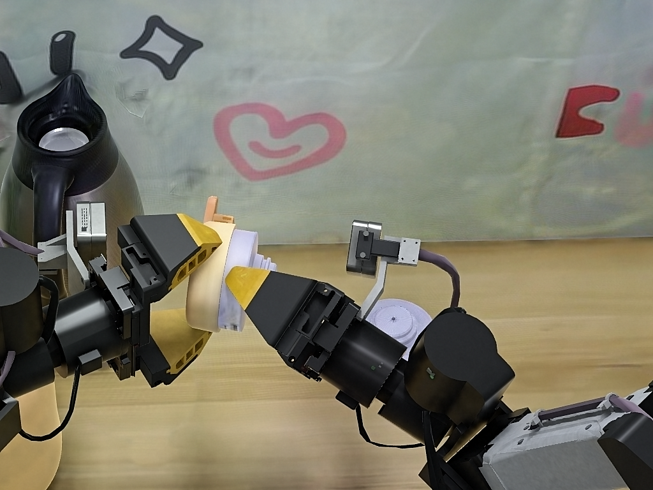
How far does the camera sit from the spot at pixel (x=319, y=73)?
6.0 feet

Say how far the spot at pixel (x=488, y=77) is from the spot at pixel (x=597, y=190).
0.7 feet

The spot at pixel (x=139, y=321) vs the spot at pixel (x=597, y=190): is the first one farther from the camera? Answer yes or no.
no

What's the camera depth reading for the spot at pixel (x=585, y=454)?
4.8 feet

is the spot at pixel (x=616, y=16) closer than 8.2 feet to the camera
Answer yes or no.
yes

What distance is there between the spot at pixel (x=585, y=454) and the spot at pixel (x=319, y=73)?
1.6 feet

